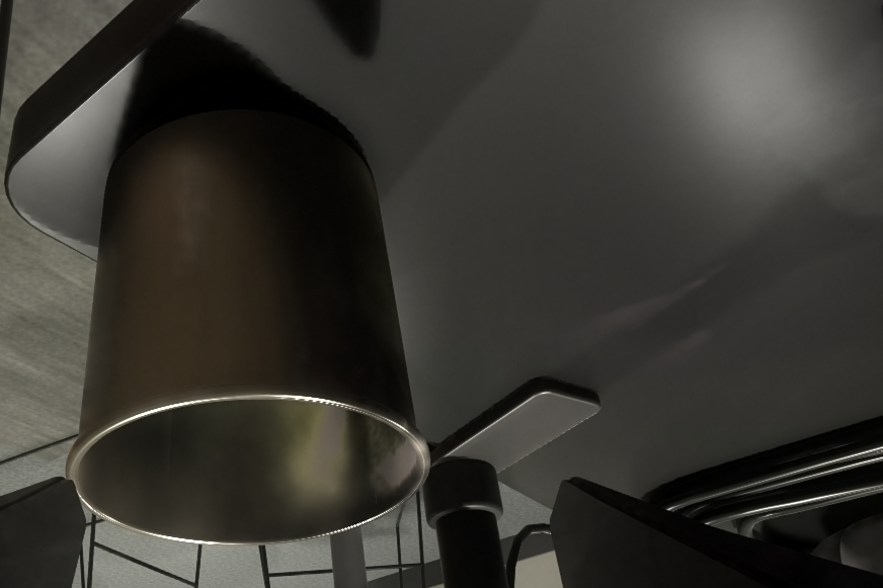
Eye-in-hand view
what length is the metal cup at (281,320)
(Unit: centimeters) Somewhere around 9.2 cm.
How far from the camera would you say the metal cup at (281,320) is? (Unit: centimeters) 14.1 cm.
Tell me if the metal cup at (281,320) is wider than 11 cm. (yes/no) No
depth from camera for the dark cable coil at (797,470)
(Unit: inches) I'd estimate 13.0 in.
